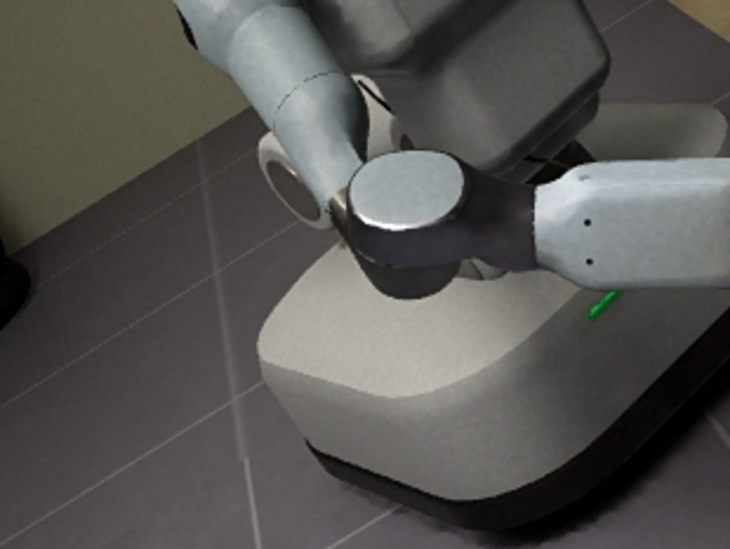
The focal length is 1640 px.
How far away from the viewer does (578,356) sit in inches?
70.21

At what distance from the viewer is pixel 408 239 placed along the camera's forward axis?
1.324 m

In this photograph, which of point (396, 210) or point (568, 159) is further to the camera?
point (568, 159)

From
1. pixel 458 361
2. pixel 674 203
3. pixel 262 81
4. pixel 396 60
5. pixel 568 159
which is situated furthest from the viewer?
pixel 568 159

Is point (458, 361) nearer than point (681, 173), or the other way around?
point (681, 173)

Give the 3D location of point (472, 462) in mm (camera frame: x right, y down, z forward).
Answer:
(119, 208, 1807)

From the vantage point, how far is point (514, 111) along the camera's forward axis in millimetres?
1680

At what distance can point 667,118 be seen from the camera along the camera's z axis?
78.30 inches

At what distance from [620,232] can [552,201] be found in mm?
61

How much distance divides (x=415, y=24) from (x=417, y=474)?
1.836 ft

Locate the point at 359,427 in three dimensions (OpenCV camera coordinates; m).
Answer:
(-0.007, 0.182, 1.945)

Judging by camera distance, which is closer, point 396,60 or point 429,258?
point 429,258

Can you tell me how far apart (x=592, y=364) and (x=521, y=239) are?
492mm

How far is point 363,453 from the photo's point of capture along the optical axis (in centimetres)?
200.5

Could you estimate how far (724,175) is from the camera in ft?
4.250

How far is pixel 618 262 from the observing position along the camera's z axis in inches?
52.11

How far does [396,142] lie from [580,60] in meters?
0.228

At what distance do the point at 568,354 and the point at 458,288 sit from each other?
0.185 meters

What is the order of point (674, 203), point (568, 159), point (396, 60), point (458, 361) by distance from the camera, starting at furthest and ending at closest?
1. point (568, 159)
2. point (458, 361)
3. point (396, 60)
4. point (674, 203)

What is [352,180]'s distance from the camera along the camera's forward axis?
1353mm

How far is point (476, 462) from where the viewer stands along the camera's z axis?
5.922 feet

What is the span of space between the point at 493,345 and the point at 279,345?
40.4 cm

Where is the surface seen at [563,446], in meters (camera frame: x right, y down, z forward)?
(0.219, 0.189, 1.794)
